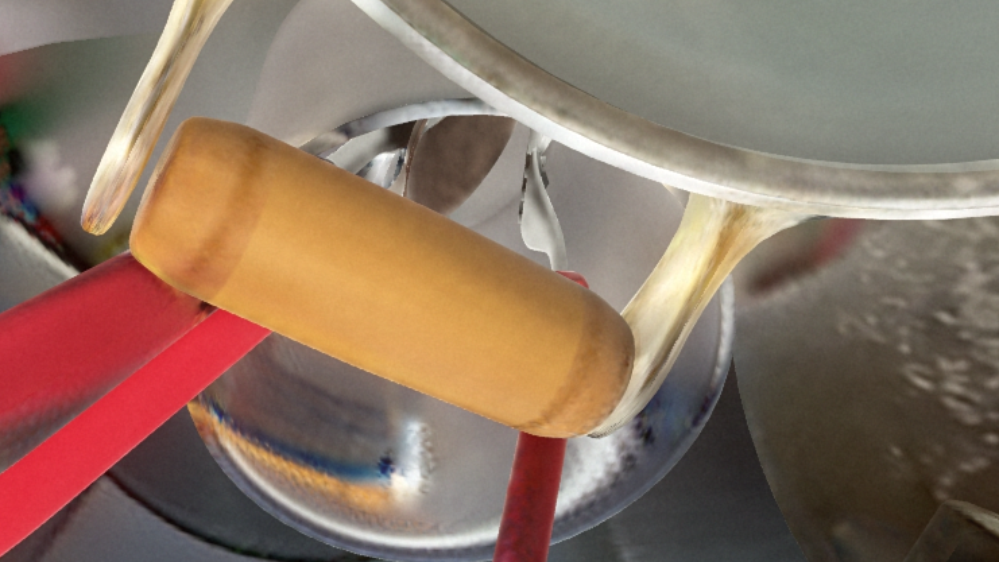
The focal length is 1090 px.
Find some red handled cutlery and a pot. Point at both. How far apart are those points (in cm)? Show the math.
Red handled cutlery: at (41, 356), depth ≈ 13.3 cm
Pot: at (543, 356), depth ≈ 14.5 cm
Difference in the image plane ≈ 6.3 cm
Depth difference = 14.5 - 13.3 = 1.2 cm
Straight-line distance = sqrt(difference in the image plane^2 + depth difference^2) = sqrt(6.3^2 + 1.2^2) = 6.4 cm
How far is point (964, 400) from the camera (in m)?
0.224
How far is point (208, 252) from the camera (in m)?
0.131
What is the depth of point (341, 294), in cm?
13.6
